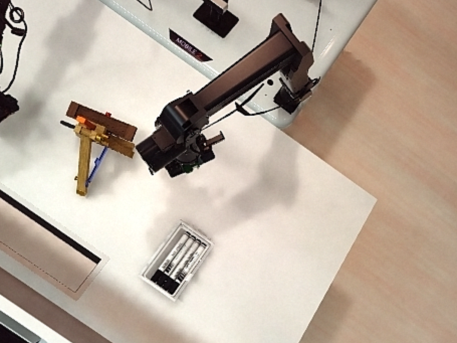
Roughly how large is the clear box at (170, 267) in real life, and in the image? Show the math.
True size ≈ 16.4 cm
Opposite edges: (156, 288), (197, 230)
Apparent size = √((197 - 156)² + (288 - 230)²) = 71 px
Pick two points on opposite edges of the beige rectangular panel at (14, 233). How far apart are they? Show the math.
True size ≈ 7.6 cm
Opposite edges: (7, 245), (27, 216)
Apparent size = √((27 - 7)² + (245 - 216)²) = 35 px
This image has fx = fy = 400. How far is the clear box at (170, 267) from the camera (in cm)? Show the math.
Depth = focal length × true size / apparent size = 400 × 16.4 / 71 = 92.4 cm
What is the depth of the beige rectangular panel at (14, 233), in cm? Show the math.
Depth = focal length × true size / apparent size = 400 × 7.6 / 35 = 86.9 cm
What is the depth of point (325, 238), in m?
1.07
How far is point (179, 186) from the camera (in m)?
1.02
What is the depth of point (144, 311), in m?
0.93
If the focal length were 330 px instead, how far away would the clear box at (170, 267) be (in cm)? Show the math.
Depth = focal length × true size / apparent size = 330 × 16.4 / 71 = 76.2 cm
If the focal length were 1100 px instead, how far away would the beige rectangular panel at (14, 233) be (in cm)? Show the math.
Depth = focal length × true size / apparent size = 1100 × 7.6 / 35 = 238.9 cm
